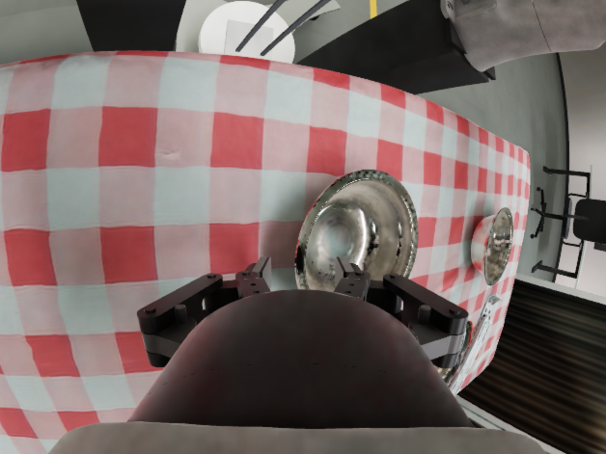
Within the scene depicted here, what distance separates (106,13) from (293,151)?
31.6 centimetres

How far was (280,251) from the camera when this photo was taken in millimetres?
233

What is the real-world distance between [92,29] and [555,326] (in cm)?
129.9

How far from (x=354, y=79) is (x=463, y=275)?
353 mm

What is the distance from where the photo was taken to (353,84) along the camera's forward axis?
0.783 ft

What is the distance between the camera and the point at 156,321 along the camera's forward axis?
96mm

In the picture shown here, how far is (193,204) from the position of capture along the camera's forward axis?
19.0 centimetres

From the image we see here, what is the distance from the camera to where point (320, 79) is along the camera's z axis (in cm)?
22.1

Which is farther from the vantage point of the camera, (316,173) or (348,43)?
(348,43)

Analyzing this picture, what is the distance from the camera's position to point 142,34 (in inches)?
11.61

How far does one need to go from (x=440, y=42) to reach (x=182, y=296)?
1.567 feet

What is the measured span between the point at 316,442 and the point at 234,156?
0.201 m

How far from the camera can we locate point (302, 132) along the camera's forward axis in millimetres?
223

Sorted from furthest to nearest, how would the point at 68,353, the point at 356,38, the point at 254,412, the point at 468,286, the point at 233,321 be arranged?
1. the point at 356,38
2. the point at 468,286
3. the point at 68,353
4. the point at 233,321
5. the point at 254,412

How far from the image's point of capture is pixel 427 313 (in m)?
0.104

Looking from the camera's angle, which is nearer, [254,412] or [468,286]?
[254,412]

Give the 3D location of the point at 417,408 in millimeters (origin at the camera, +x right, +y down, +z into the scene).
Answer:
(15, 23, 29)

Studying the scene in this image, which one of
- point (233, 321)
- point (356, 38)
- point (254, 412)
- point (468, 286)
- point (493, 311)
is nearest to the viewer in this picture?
point (254, 412)

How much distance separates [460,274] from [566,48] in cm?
39.8

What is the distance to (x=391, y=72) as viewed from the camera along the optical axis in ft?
1.489

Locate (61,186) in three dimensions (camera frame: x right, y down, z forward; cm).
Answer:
(-16.1, -2.7, 13.8)

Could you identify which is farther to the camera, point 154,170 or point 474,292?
point 474,292

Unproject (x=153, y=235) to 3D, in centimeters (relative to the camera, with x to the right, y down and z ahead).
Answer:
(-10.4, 0.6, 17.9)
